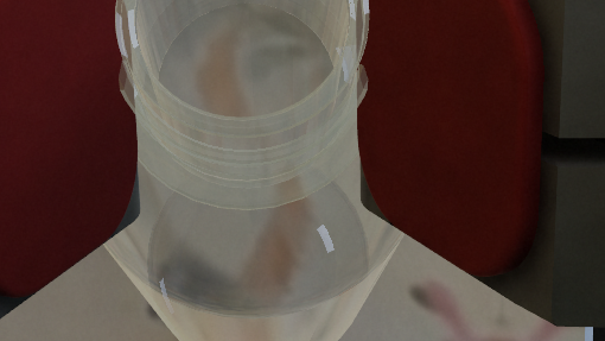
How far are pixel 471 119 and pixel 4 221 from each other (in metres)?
0.045

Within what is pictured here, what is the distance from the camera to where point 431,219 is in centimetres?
12.4

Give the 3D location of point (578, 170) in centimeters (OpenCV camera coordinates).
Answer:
(2.4, 0.0, 10.7)

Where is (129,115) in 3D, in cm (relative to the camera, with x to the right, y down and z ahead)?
(-1.9, -0.6, 13.1)

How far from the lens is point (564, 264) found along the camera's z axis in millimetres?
110

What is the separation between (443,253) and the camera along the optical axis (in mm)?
123

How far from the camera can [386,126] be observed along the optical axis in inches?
5.08

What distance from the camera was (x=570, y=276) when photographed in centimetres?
11.0

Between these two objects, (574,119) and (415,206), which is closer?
(574,119)

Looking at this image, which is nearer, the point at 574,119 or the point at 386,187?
the point at 574,119

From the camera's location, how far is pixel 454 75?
0.377 ft

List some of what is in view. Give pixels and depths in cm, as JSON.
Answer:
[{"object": "clear bottle", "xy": [220, 92], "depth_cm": 23.7}]

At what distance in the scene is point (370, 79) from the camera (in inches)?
5.14

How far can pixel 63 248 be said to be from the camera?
12.0 centimetres
